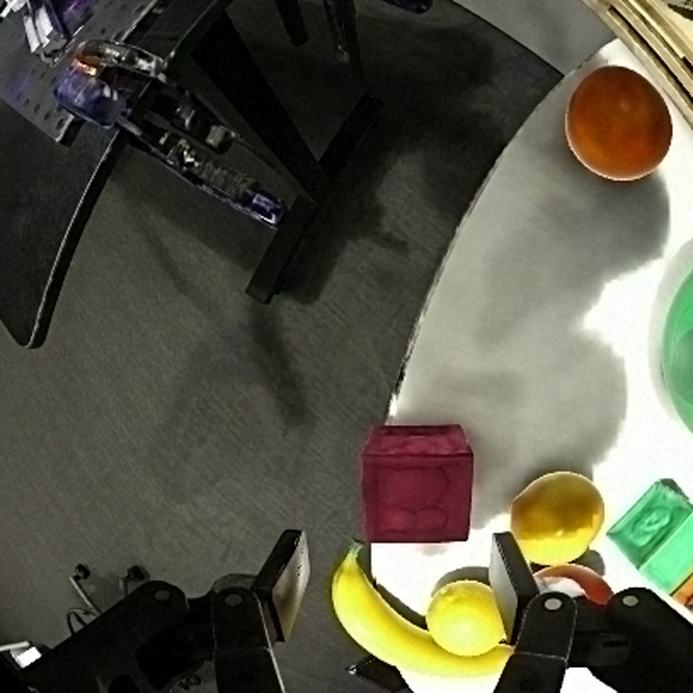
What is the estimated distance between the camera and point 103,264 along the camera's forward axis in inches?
43.97

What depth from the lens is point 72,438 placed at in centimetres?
121.2

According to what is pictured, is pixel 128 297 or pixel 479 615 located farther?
pixel 128 297

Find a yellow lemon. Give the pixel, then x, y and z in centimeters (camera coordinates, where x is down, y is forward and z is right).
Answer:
(470, 605), at (16.6, 19.5, 6.8)

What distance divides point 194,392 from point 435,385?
3.276 feet

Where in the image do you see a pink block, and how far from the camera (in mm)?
(421, 496), 182 mm

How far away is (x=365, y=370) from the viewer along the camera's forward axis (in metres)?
0.99

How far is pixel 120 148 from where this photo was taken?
20.4 cm

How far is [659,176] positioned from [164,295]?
118.1 centimetres

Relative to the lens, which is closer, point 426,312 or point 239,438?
point 426,312

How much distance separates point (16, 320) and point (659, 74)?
1.735 feet

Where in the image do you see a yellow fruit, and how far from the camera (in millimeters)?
(569, 518), 170 millimeters

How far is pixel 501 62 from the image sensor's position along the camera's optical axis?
837 millimetres

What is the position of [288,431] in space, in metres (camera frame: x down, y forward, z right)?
(0.235, 1.038, -0.161)

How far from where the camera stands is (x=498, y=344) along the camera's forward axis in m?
0.22

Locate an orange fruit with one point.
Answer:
(625, 137)

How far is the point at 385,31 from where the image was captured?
0.89m

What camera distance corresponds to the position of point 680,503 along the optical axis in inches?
6.77

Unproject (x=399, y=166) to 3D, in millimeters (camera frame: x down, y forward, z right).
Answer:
(-473, 923, 131)

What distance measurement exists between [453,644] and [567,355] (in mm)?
202

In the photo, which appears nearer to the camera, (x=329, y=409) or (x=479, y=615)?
(x=479, y=615)
